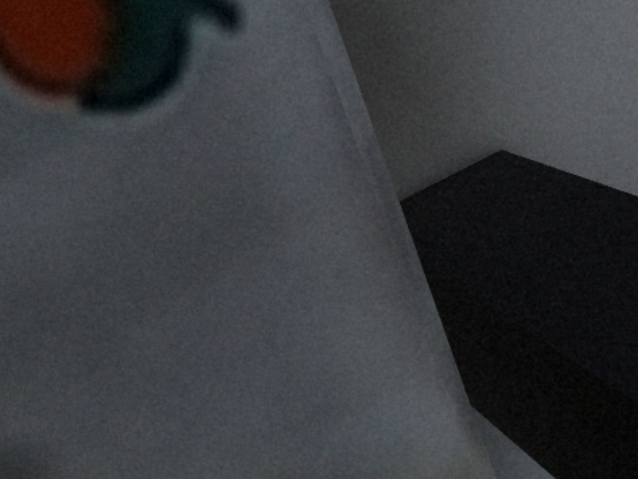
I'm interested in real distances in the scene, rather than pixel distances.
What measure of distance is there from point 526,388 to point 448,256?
124mm

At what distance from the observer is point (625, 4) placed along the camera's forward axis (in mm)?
977

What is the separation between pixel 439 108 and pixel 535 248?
22.0 cm

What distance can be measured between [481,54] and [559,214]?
0.20 metres

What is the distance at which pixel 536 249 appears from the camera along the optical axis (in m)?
0.76

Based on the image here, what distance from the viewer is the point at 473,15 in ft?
3.10

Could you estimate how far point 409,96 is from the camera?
94.4cm

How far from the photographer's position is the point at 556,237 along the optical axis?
768mm

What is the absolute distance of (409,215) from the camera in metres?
0.91

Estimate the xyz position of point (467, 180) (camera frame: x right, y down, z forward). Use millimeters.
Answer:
(115, -45, 933)

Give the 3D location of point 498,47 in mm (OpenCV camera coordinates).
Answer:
(141, -151, 955)

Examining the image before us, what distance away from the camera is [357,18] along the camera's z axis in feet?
3.01

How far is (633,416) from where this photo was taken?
0.57 metres

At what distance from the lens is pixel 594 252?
0.73m

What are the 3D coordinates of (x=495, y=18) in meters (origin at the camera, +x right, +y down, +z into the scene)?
(0.138, -0.173, 0.949)
